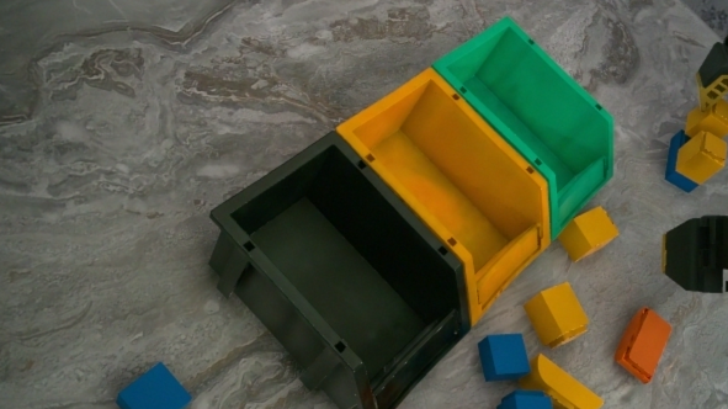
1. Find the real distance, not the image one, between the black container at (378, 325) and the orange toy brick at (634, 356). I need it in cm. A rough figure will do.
Approximately 22 cm
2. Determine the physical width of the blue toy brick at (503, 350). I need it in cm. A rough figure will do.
Approximately 4 cm
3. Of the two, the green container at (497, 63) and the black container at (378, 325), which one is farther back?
The green container
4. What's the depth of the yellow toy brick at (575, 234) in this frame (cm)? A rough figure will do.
Approximately 72 cm
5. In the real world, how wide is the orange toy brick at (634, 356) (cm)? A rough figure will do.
Approximately 4 cm
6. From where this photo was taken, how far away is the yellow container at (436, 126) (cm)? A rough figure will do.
Approximately 70 cm
